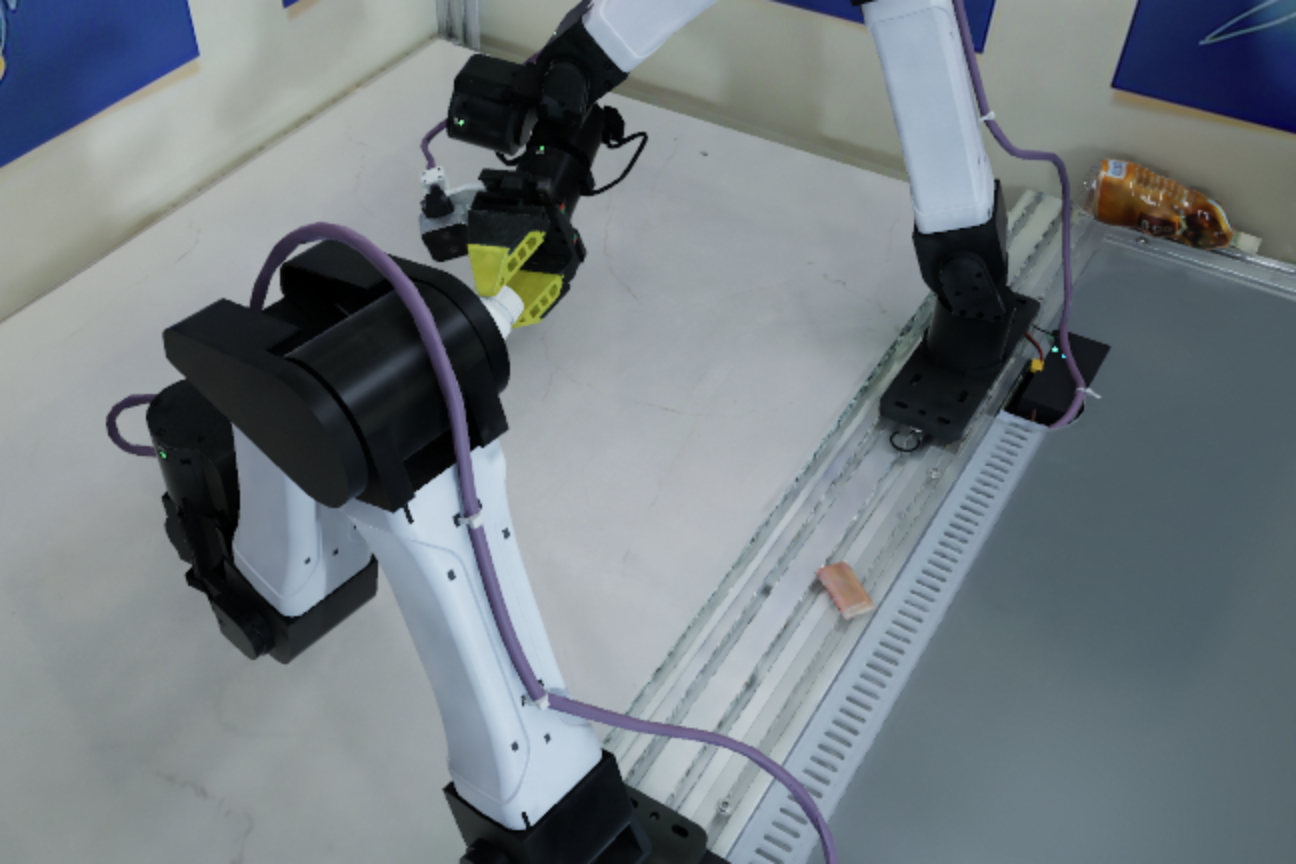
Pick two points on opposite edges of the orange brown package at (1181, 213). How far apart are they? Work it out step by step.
Actual size ≈ 16.8 cm
Edge pixels: (1084, 181), (1261, 240)
Size in pixels = sqrt((1261 - 1084)^2 + (240 - 181)^2) = 187 px
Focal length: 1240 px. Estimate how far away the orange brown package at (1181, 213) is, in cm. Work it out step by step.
Distance from the camera = focal length * actual size / size in pixels = 1240 * 16.8 / 187 = 111.4 cm
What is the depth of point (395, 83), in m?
1.477
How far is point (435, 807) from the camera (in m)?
0.793
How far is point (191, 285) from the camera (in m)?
1.202
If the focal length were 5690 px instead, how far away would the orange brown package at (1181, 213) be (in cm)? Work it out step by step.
Distance from the camera = focal length * actual size / size in pixels = 5690 * 16.8 / 187 = 511.2 cm
